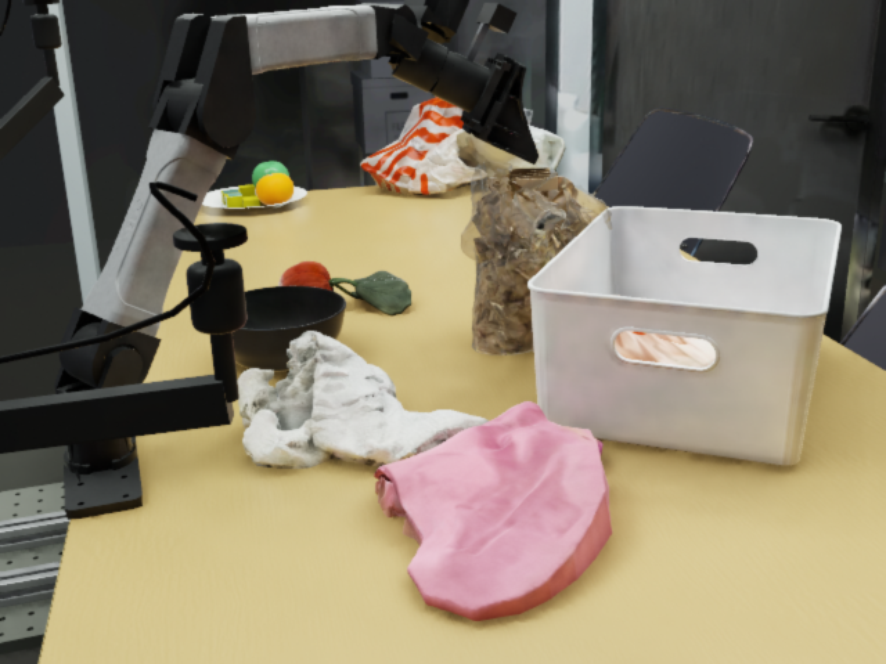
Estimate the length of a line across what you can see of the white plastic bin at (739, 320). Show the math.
Physical span ~ 27.4 cm
Edge pixels: (531, 303), (820, 344)
Span in the image = sqrt((820 - 531)**2 + (344 - 303)**2) = 292 px
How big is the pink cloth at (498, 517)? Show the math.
Physical span ~ 17.9 cm
Edge pixels: (414, 556), (604, 470)
Span in the image = sqrt((604 - 414)**2 + (556 - 470)**2) = 209 px
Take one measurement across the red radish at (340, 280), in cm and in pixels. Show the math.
Physical span ~ 17.8 cm
Edge pixels: (289, 267), (410, 299)
Span in the image = sqrt((410 - 289)**2 + (299 - 267)**2) = 125 px
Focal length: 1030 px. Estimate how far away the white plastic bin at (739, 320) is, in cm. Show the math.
Distance = focal length * physical span / span in the image = 1030 * 27.4 / 292 = 96.7 cm
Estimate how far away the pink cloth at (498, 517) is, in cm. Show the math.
Distance = focal length * physical span / span in the image = 1030 * 17.9 / 209 = 88.2 cm
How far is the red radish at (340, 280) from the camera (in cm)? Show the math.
Distance = focal length * physical span / span in the image = 1030 * 17.8 / 125 = 146.7 cm
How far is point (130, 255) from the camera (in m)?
1.00
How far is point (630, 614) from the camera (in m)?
0.79
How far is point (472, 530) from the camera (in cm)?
84.6
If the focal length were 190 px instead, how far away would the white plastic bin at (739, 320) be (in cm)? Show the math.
Distance = focal length * physical span / span in the image = 190 * 27.4 / 292 = 17.8 cm
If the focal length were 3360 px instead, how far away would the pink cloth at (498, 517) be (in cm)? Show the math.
Distance = focal length * physical span / span in the image = 3360 * 17.9 / 209 = 287.8 cm
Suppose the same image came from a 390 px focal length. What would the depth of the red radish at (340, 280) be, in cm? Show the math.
Distance = focal length * physical span / span in the image = 390 * 17.8 / 125 = 55.5 cm
